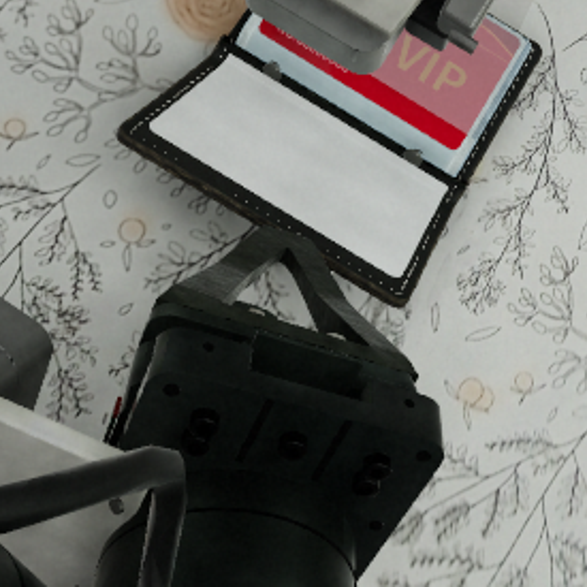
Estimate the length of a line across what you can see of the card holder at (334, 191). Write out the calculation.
Actual size ≈ 10.6 cm
Edge pixels: (228, 32), (471, 179)
Size in pixels = √((471 − 228)² + (179 − 32)²) = 284 px
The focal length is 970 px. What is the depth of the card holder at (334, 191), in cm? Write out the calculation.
Distance = focal length × actual size ÷ size in pixels = 970 × 10.6 ÷ 284 = 36.2 cm
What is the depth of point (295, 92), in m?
0.36
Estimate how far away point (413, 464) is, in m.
0.21
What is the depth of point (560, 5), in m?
0.40
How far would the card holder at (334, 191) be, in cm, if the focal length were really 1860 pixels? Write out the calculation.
Distance = focal length × actual size ÷ size in pixels = 1860 × 10.6 ÷ 284 = 69.4 cm
